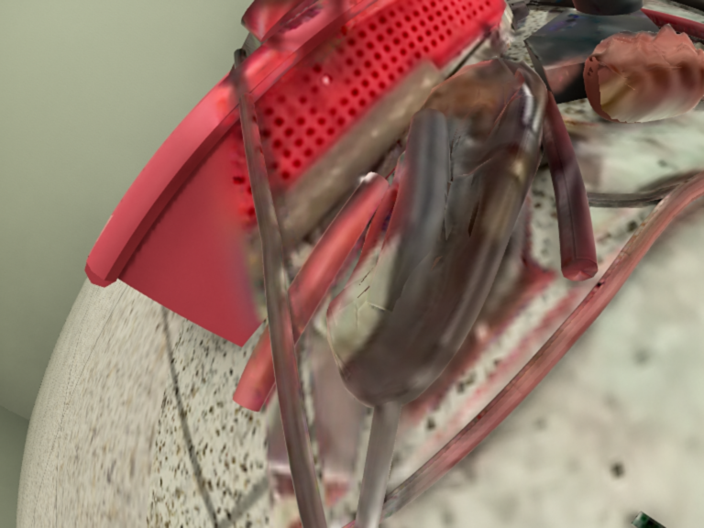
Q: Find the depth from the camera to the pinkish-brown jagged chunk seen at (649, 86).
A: 5.4 centimeters
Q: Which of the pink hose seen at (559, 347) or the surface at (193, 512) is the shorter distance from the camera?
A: the pink hose seen at (559, 347)
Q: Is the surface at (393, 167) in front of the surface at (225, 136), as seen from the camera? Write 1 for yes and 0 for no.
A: 0
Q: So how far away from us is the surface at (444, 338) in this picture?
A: 6.6 centimeters
